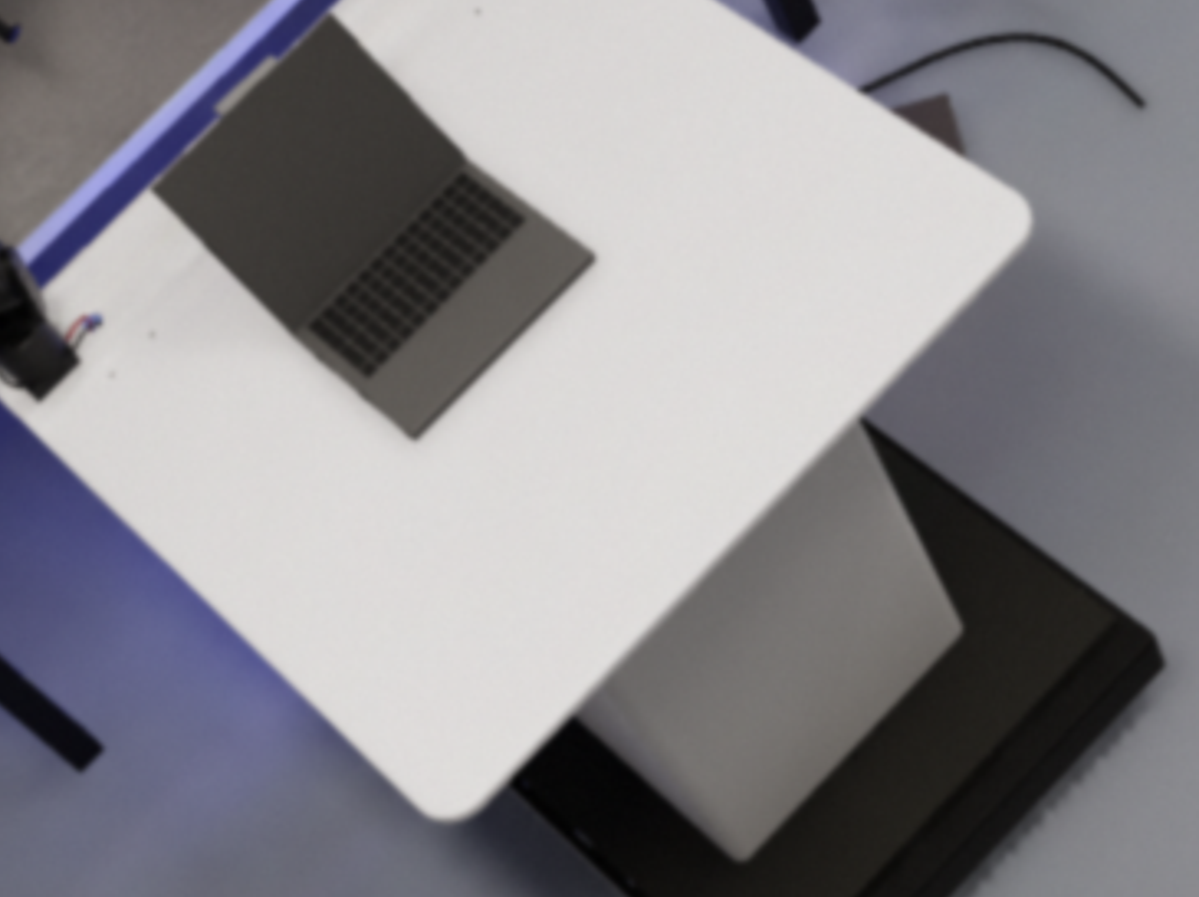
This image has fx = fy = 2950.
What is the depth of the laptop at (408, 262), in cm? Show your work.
Actual span: about 32.2 cm
Edge pixels: (239, 99), (504, 354)
Apparent span = sqrt((504 - 239)^2 + (354 - 99)^2) = 368 px
Depth = focal length * actual span / apparent span = 2950 * 32.2 / 368 = 258.1 cm
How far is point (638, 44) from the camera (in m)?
2.59
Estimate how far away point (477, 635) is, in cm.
234.0
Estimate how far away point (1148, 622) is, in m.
2.96
